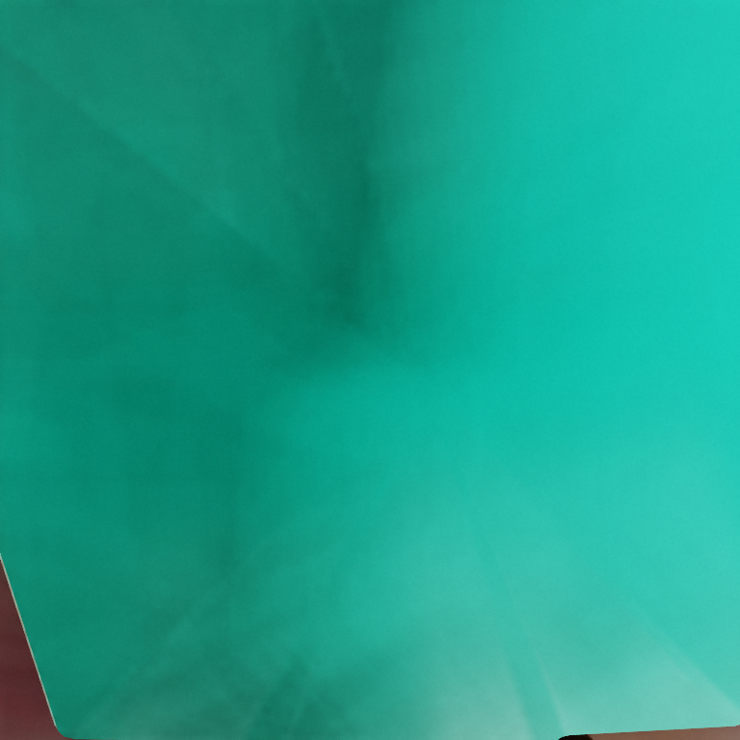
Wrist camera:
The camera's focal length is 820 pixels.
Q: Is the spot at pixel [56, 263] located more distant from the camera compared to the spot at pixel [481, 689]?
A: no
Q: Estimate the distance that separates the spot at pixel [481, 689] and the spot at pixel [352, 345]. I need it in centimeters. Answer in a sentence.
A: A straight line from the spot at pixel [481, 689] to the spot at pixel [352, 345] would be 3.4 cm long.
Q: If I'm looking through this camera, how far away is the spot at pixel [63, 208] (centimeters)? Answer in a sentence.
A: The camera's distance to the spot at pixel [63, 208] comes out to 4.0 cm.
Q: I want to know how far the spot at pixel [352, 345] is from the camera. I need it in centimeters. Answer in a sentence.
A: The photo places the spot at pixel [352, 345] at a depth of 4.5 cm.
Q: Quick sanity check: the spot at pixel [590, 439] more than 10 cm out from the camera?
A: no
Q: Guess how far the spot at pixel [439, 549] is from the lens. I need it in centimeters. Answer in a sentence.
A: The depth of the spot at pixel [439, 549] is 5.4 cm.
